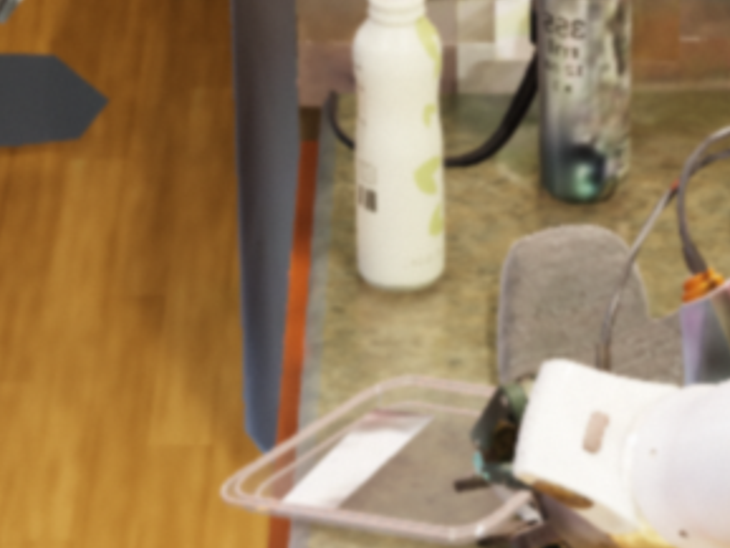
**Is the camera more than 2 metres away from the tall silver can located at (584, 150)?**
yes

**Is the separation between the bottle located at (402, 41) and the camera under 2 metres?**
no

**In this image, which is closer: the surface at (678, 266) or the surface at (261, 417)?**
the surface at (678, 266)

